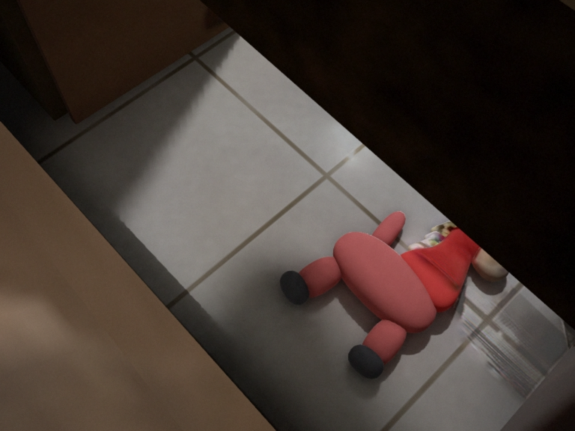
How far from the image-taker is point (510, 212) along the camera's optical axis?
434 mm

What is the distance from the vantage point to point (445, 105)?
416 millimetres

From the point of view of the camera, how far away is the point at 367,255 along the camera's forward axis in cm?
98.8

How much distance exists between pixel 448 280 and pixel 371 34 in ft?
2.062

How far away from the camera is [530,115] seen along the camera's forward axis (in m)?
0.363

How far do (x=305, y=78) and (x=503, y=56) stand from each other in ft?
0.707

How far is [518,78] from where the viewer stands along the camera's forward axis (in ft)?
1.158

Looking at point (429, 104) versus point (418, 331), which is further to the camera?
point (418, 331)

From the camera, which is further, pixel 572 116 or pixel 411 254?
pixel 411 254

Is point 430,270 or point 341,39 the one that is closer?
point 341,39

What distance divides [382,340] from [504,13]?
67.8cm

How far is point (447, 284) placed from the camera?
0.978 m

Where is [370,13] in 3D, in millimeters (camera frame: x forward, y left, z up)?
(416, -55, 135)

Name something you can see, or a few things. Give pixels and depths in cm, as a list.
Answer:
- red plush toy (409, 281): 97.1 cm

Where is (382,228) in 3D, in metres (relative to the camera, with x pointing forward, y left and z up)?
(1.041, -0.158, -0.022)

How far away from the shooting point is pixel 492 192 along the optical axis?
0.435 metres

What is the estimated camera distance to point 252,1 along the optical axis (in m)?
0.524

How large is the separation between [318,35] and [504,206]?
19.0 cm
